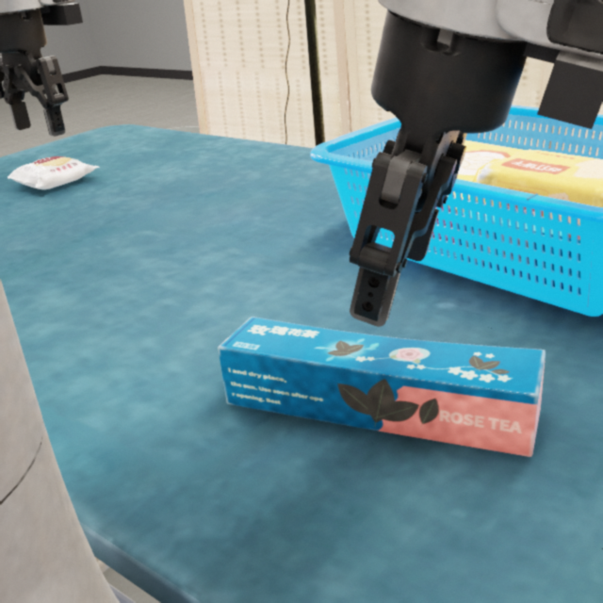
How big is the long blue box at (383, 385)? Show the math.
Actual span ≈ 21.3 cm
Edge pixels: (221, 367), (540, 403)
Apparent span = √((540 − 221)² + (403 − 367)²) = 321 px
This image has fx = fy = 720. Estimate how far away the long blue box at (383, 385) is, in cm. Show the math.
Depth = focal length × actual span / apparent span = 720 × 21.3 / 321 = 47.8 cm
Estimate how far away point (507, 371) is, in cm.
44.7
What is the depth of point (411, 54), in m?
0.348
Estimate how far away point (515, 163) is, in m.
0.640
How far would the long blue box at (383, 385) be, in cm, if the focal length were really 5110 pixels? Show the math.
Depth = focal length × actual span / apparent span = 5110 × 21.3 / 321 = 339.1 cm
